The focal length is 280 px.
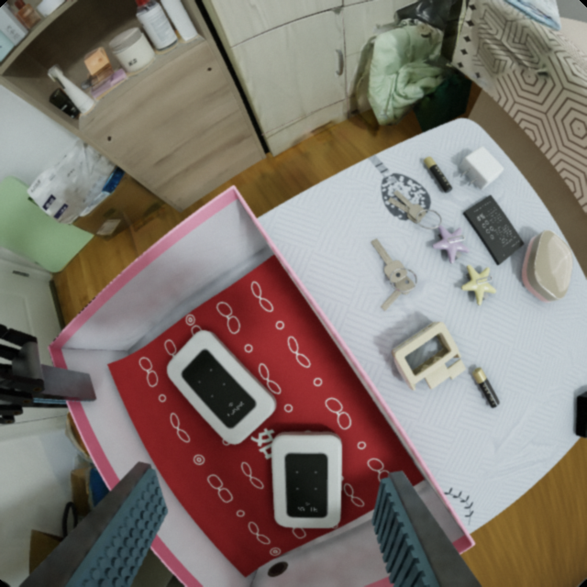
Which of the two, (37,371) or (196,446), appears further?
(196,446)

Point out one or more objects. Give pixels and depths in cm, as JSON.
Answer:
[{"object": "rounded case", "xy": [555, 256], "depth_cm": 19.7}, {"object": "white wifi router", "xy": [241, 395], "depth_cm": 21.3}, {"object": "white charger", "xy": [473, 163], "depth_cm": 23.3}, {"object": "thin black rectangular slab", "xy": [505, 234], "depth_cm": 23.1}]

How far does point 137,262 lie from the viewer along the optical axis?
0.162 metres

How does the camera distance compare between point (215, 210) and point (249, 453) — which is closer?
point (215, 210)

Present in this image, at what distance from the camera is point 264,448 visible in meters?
0.217

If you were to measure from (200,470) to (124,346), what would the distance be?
148 mm

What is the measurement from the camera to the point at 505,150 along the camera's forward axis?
618mm

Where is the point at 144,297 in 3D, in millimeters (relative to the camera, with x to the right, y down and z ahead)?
(-121, 3, 208)

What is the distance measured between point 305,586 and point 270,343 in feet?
0.720

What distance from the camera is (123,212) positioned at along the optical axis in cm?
101.7

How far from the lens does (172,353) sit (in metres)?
0.241

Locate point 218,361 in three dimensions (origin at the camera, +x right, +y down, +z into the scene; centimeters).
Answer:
(-6.1, 5.6, 22.0)

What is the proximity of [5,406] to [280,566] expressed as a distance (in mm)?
271

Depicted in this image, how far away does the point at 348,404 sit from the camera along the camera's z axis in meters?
0.213

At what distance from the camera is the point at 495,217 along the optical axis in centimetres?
23.6

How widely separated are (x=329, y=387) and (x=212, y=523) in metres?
0.170

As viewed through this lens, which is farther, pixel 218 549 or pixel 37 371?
pixel 218 549

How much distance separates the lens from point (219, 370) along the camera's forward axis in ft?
0.717
